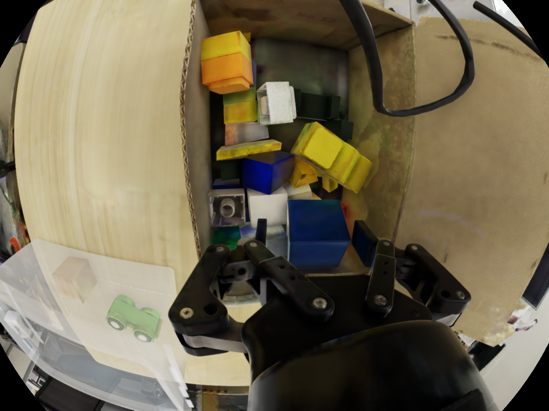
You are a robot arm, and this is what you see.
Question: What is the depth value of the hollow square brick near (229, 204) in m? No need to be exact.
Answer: Approx. 0.18 metres

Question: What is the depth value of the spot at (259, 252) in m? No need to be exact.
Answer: Approx. 0.11 metres

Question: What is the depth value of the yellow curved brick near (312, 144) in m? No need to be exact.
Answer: Approx. 0.16 metres

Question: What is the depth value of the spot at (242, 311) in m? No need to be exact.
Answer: Approx. 0.30 metres

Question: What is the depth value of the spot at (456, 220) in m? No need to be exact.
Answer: Approx. 0.12 metres

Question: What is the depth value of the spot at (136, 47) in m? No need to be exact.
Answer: Approx. 0.15 metres

